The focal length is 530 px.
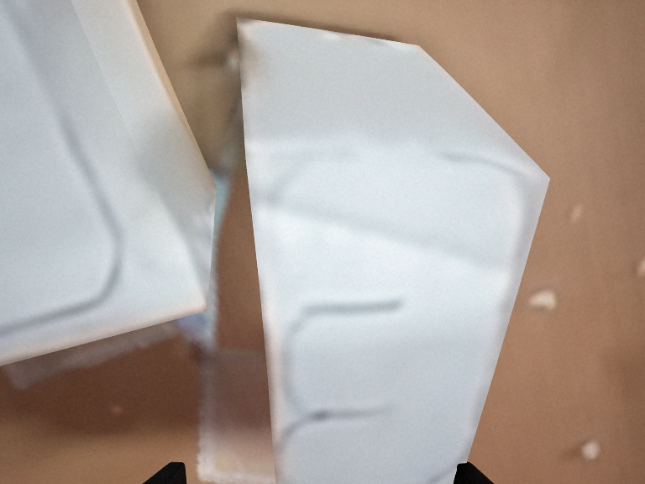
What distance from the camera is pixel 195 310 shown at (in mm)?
88

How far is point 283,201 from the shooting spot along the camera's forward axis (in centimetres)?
6.6

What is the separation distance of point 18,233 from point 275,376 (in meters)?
0.05

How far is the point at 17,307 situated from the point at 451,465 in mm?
83

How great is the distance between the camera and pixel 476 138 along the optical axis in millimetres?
76

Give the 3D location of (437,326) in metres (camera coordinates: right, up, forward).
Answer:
(0.018, -0.013, 0.082)

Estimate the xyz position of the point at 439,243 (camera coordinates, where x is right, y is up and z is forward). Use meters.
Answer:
(0.016, 0.000, 0.073)

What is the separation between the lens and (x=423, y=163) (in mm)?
68

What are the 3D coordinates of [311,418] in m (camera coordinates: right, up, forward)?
(-0.002, -0.029, 0.088)

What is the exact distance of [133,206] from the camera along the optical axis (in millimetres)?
82

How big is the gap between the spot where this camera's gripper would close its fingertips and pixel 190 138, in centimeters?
8.1

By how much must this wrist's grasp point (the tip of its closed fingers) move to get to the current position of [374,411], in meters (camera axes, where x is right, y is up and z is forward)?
(0.010, 0.021, -0.018)

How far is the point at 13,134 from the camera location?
0.08m

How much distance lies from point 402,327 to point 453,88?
4.2 cm

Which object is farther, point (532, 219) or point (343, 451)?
point (343, 451)

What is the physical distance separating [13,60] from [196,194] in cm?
4.1

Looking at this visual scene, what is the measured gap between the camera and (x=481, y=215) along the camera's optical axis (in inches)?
2.83

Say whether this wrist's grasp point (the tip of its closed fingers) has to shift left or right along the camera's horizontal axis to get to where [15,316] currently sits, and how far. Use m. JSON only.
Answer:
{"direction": "left", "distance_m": 0.050}

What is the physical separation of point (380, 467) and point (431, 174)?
59 millimetres

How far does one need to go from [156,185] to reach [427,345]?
0.05 metres

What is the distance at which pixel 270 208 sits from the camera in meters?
0.07

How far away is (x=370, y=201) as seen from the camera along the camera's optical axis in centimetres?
6.8
